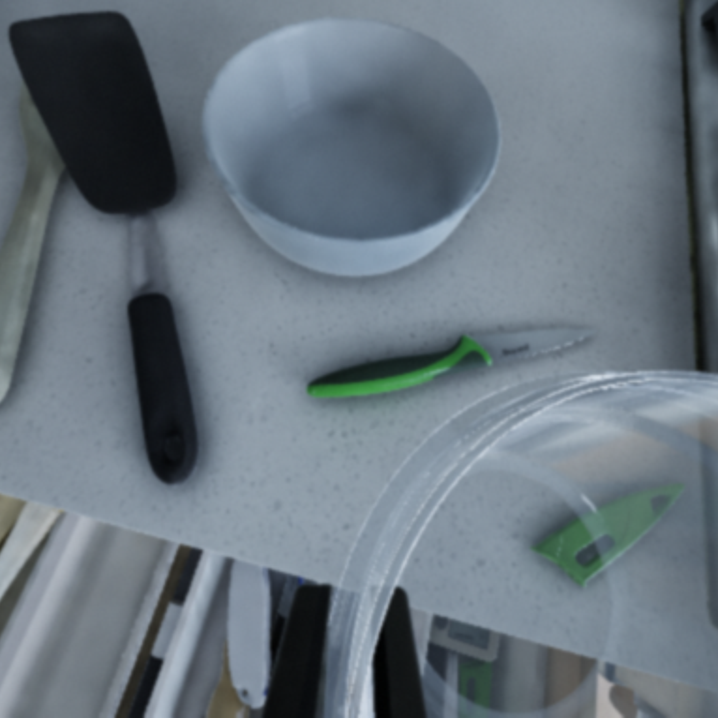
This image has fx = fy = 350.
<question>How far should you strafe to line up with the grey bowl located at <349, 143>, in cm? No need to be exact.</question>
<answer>Left: 1cm</answer>
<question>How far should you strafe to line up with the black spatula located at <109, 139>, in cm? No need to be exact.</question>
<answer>Left: 17cm</answer>
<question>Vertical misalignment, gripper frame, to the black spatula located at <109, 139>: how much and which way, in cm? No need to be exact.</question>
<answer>Up: 18cm</answer>
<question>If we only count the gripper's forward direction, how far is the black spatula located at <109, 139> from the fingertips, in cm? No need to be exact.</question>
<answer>18cm</answer>
